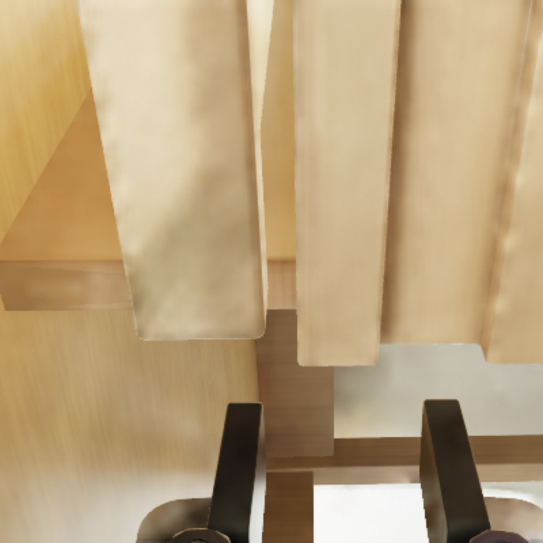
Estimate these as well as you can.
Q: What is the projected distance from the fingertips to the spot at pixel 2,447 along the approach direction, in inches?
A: 0.7
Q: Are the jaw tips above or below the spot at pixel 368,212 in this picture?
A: below
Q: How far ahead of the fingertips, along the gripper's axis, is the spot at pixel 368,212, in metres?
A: 0.009
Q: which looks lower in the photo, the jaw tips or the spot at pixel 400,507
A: the spot at pixel 400,507
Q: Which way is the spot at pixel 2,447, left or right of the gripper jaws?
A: left
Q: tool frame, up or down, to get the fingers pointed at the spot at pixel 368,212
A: up
